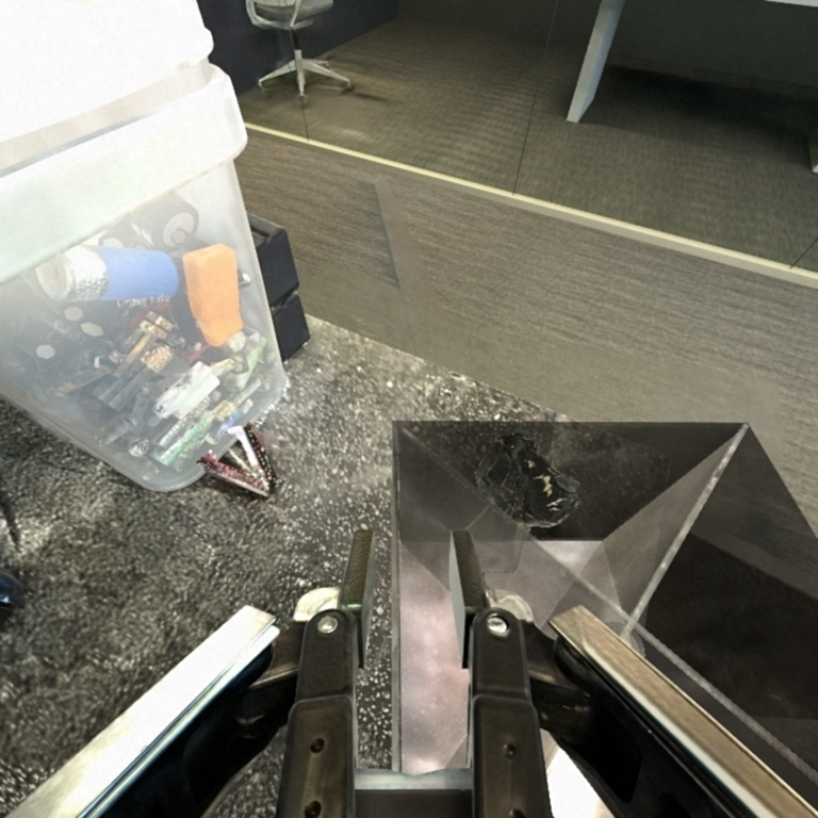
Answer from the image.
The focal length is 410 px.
1. How far should the end effector advance along its axis to be level with the clip at x=244, y=480? Round it.
5 inches.
2. If I want the jaws centered on pixel x=164, y=7 vertically in the wrist view, how far up or down do I go? Round it.
Up 8 inches.
3. How far back from the lens is pixel x=357, y=486? Round it.
12 inches.
4. How far apart sideways are the gripper tips and the clip at x=244, y=480, and in what direction? Round it.
Left 5 inches.
5. Along the gripper's forward direction, how far do the fingertips have left to pixel x=71, y=67? Round it.
2 inches.
